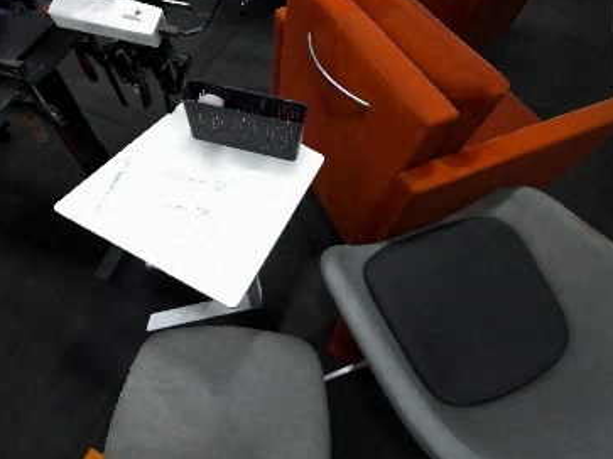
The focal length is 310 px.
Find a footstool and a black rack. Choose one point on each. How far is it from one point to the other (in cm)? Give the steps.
Footstool: at (249, 410), depth ≈ 71.6 cm
Black rack: at (245, 125), depth ≈ 65.2 cm
Gap across the image ≈ 62.6 cm
Depth gap = 71.6 - 65.2 = 6.4 cm
Straight-line distance = √(gap across the image² + depth gap²) = √(62.6² + 6.4²) = 62.9 cm
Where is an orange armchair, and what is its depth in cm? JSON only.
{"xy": [385, 129], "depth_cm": 77.4}
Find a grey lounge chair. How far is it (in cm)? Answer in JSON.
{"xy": [564, 397], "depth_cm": 72.8}
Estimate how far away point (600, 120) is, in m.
0.88
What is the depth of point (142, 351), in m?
0.79
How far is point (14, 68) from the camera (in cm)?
56.8
